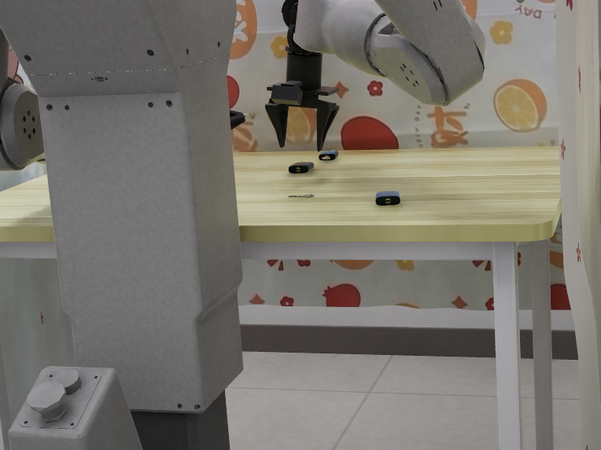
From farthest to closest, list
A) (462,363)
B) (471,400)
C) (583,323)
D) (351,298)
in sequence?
(462,363) > (471,400) > (351,298) > (583,323)

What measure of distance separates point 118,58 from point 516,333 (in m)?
0.627

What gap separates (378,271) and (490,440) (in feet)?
2.203

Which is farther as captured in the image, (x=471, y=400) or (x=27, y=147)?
(x=471, y=400)

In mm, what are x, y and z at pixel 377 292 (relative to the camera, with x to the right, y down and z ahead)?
(143, 126, 2199)

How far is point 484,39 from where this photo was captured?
1479mm

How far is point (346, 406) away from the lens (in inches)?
114.80

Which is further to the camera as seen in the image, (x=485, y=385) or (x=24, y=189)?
(x=485, y=385)

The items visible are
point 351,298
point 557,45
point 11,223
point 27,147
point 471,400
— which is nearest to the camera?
point 557,45

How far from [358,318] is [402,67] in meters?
1.839

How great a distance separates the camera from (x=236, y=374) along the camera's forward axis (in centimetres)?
153.6

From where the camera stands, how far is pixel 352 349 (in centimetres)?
329.5

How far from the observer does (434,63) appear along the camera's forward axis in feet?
4.685

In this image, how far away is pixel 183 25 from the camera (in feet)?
4.407

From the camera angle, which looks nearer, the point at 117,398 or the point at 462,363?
the point at 117,398

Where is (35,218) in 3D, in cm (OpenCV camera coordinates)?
(-38.0, -0.9, 170.6)

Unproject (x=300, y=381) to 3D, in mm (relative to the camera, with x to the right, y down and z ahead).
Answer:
(-1, 413, 3116)

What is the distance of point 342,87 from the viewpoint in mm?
2093

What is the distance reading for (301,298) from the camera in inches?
88.02

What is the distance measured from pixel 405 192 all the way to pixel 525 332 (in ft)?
5.058

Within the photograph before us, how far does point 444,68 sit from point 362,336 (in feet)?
6.269

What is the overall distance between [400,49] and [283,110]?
1.616 feet

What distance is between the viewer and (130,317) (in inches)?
56.02
